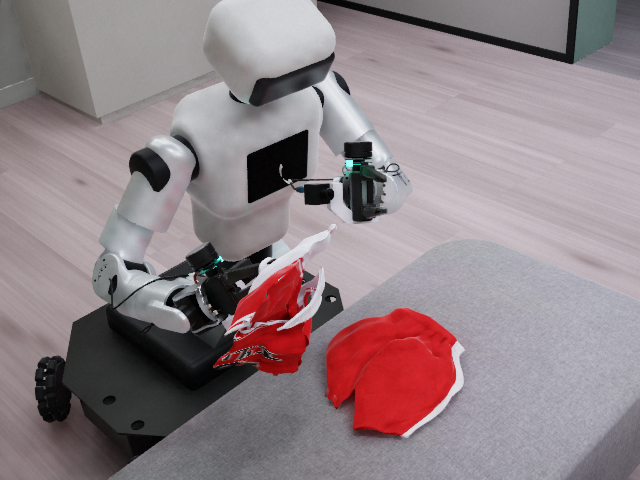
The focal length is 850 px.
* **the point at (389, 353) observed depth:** 1.44 meters
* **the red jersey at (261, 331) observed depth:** 1.17 meters
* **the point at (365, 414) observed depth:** 1.37 meters
